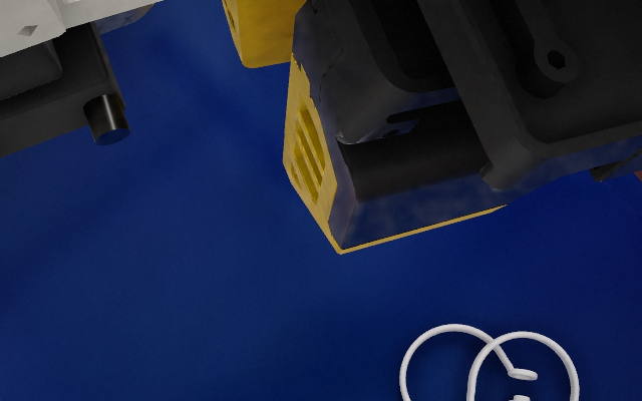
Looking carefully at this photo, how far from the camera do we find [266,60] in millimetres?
239

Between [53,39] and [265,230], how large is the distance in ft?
1.222

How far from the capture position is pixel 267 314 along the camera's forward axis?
494 millimetres

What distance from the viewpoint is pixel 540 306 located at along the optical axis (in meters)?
0.499

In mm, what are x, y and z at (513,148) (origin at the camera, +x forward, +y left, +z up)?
(130, -21, 6)

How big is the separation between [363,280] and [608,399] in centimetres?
11.2

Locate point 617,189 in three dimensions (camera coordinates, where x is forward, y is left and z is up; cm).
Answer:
(51.4, -12.9, 0.5)

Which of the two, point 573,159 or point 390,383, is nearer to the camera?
point 573,159

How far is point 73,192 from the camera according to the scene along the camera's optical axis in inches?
19.84

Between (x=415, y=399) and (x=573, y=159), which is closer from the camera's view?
(x=573, y=159)

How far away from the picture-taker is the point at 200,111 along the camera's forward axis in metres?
0.516

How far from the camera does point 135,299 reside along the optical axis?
0.493m

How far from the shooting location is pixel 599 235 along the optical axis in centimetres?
50.8

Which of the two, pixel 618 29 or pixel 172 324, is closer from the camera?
pixel 618 29

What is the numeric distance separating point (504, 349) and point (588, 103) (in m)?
0.364

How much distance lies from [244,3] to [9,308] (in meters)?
0.310

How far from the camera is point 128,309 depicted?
1.614 ft

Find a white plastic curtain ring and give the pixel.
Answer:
(402, 377)
